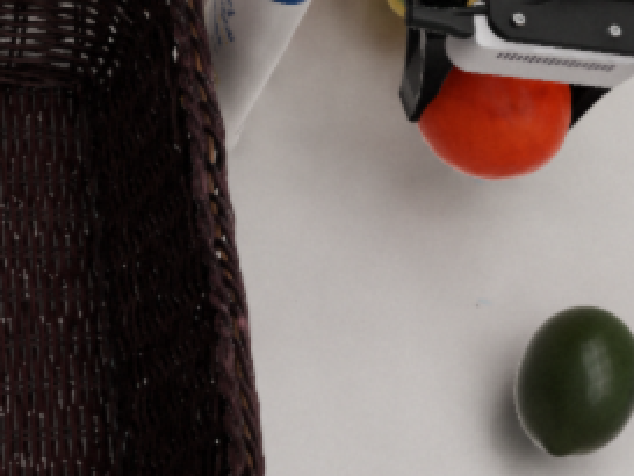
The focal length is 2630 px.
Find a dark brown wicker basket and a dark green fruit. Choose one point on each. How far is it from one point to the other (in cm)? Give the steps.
Dark brown wicker basket: at (212, 381), depth ≈ 111.0 cm
Dark green fruit: at (591, 351), depth ≈ 120.0 cm
Offset in the image plane ≈ 16.3 cm
Depth offset = 120.0 - 111.0 = 9.0 cm
Straight-line distance = sqrt(offset in the image plane^2 + depth offset^2) = sqrt(16.3^2 + 9.0^2) = 18.6 cm
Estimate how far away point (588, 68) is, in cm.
112.5
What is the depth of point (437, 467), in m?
1.216
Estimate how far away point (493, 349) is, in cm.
125.7
